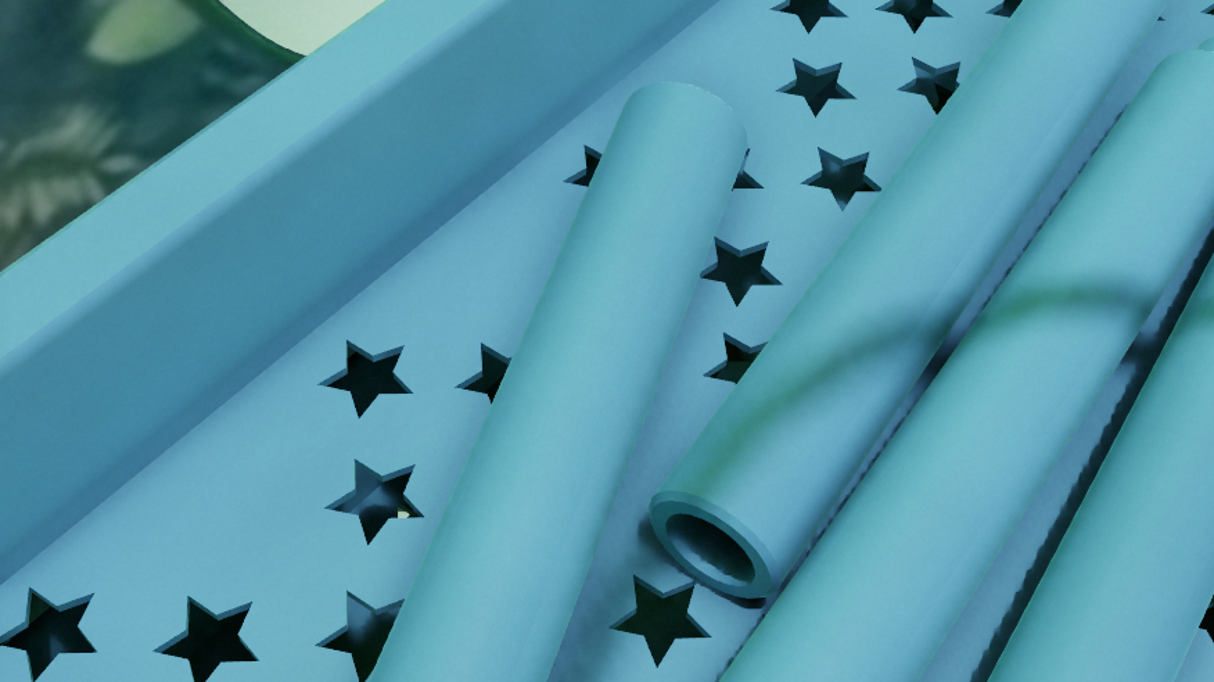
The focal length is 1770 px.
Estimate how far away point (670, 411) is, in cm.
23.7
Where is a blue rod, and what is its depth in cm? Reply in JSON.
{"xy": [1137, 573], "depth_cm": 20.6}
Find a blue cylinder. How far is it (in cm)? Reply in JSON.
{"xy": [494, 652], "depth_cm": 19.5}
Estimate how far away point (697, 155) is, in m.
0.241
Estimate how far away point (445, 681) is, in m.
0.191
